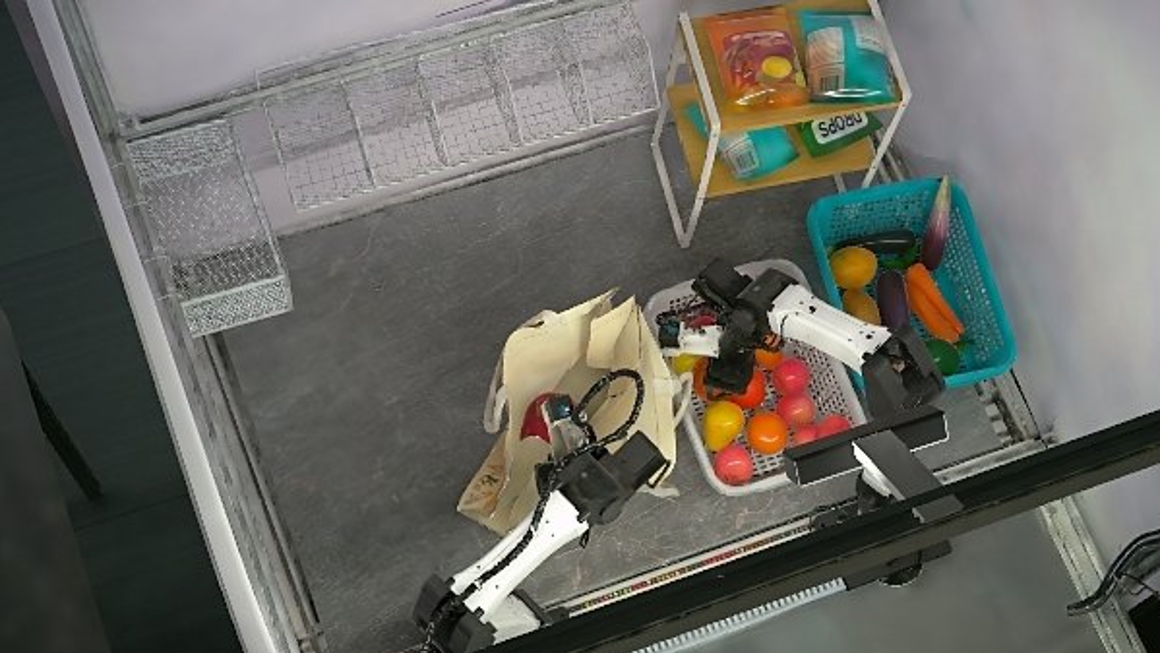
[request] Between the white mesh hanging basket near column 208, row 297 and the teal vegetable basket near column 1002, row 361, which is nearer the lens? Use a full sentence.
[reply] Of the teal vegetable basket near column 1002, row 361 and the white mesh hanging basket near column 208, row 297, the lower depth value goes to the white mesh hanging basket.
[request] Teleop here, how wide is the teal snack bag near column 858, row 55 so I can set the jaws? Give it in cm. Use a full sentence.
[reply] Measured across, the teal snack bag near column 858, row 55 comes to 12 cm.
